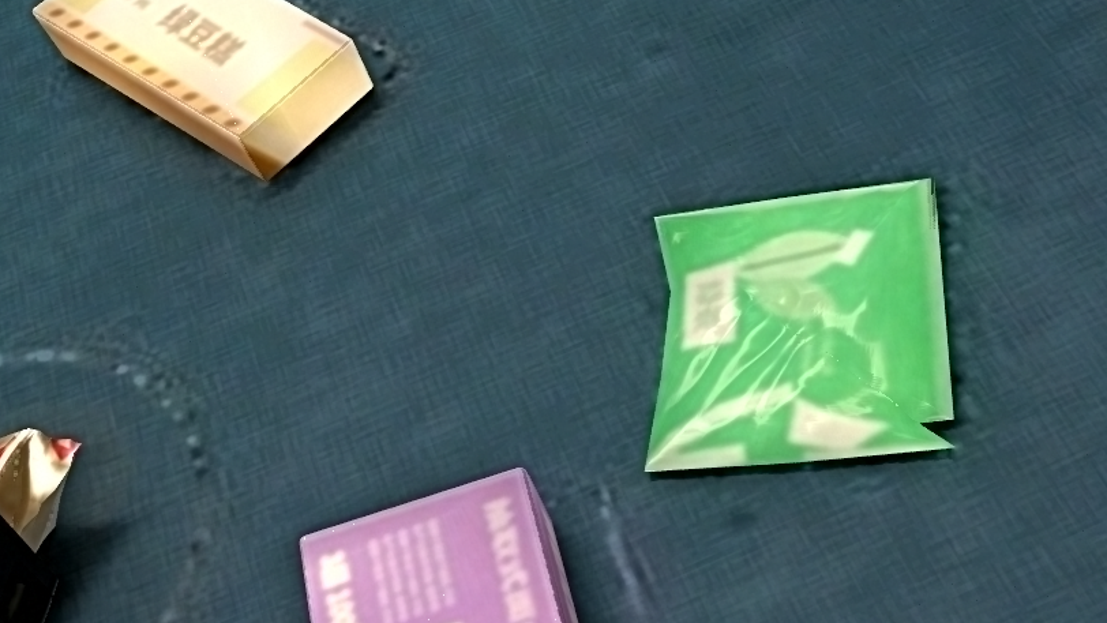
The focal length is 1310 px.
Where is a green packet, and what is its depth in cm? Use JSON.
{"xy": [809, 364], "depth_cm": 38.9}
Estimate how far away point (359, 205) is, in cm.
45.1
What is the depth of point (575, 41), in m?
0.479
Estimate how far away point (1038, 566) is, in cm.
36.2
